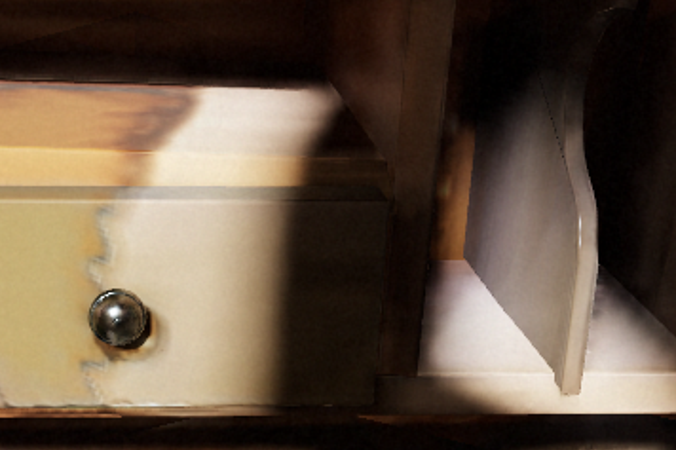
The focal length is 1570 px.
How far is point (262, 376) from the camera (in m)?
0.59
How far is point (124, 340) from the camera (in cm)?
56.3
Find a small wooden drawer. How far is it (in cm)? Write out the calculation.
Position in the image: (192, 312)
Edge pixels: (111, 186), (111, 406)
Span in the image = 406 - 186 = 220 px
Physical span: about 8.3 cm
Depth = focal length * physical span / span in the image = 1570 * 8.3 / 220 = 59.2 cm
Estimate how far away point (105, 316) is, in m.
0.56
